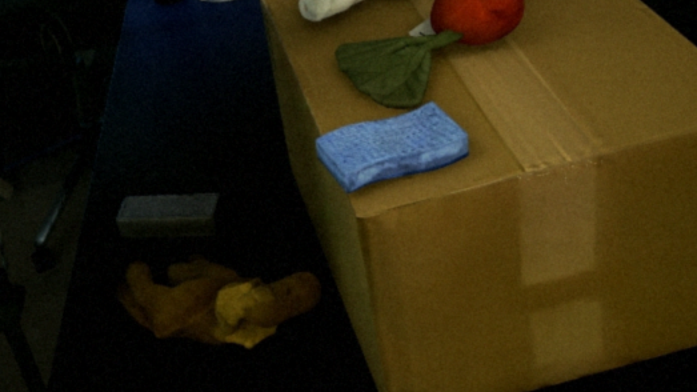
How far back from the lens is the plush radish at pixel (379, 62)? Answer: It's about 94 centimeters away.
Roughly how far is the blue sponge at pixel (437, 136) from the plush radish at pixel (379, 62) in the actual scene? Answer: Around 15 centimeters.
depth of the spot at (483, 246) Answer: Around 83 centimeters.
Work out how far the brown plush toy at pixel (237, 316) is from the spot at (651, 147). Answer: ~44 centimeters
